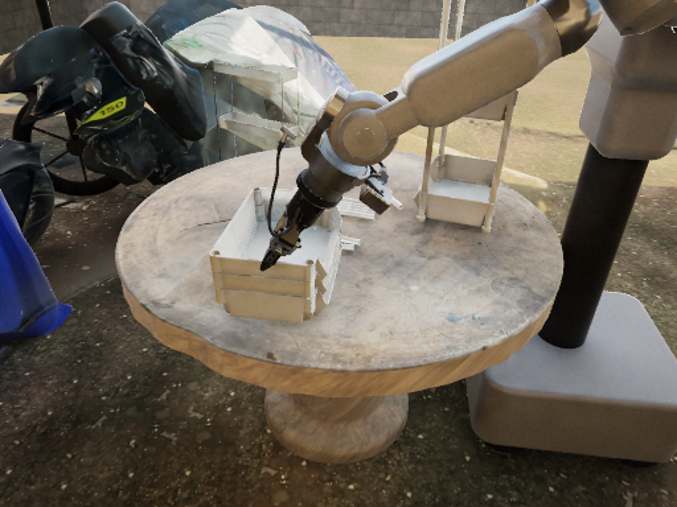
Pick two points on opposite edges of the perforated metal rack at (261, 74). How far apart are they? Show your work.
Physical span ≈ 27.1 cm
Edges: (255, 67), (255, 134)
Apparent span = 134 - 67 = 67 px
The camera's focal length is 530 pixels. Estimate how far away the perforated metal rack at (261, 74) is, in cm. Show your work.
Distance = focal length × physical span / apparent span = 530 × 27.1 / 67 = 214.4 cm
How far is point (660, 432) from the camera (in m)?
1.276
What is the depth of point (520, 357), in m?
1.364
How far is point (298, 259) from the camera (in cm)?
97.2
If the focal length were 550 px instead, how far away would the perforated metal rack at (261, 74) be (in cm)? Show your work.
Distance = focal length × physical span / apparent span = 550 × 27.1 / 67 = 222.5 cm
